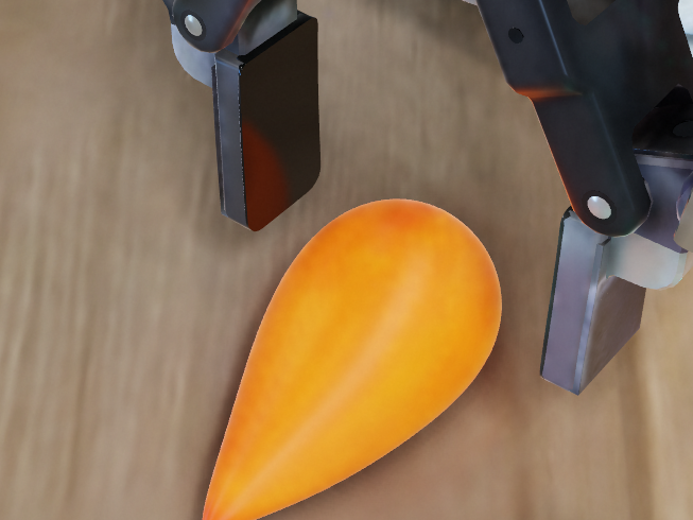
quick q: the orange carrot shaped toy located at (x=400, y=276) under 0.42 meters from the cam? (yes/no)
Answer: Yes.
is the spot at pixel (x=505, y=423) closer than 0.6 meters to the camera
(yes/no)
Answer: Yes.
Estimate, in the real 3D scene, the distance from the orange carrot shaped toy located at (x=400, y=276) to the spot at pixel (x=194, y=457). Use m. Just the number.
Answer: 0.051
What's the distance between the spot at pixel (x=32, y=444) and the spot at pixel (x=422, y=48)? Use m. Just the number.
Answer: 0.126
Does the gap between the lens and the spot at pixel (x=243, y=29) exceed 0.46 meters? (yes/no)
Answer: No.
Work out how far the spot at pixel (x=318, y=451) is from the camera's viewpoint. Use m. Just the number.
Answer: 0.274
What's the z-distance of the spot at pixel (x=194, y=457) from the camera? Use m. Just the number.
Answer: 0.293
